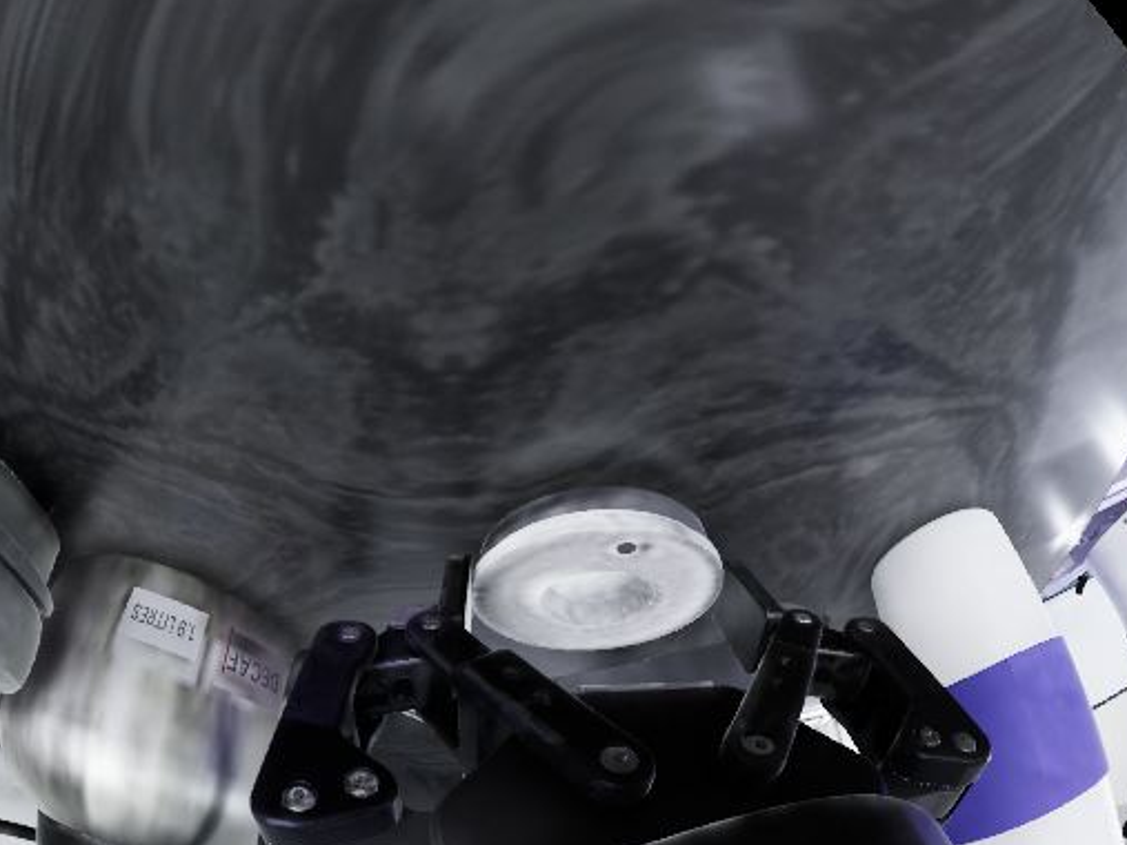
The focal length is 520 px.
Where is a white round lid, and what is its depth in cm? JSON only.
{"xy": [607, 590], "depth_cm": 17.8}
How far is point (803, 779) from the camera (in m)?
0.073
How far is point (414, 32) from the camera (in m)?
0.061
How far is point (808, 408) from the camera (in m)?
0.124
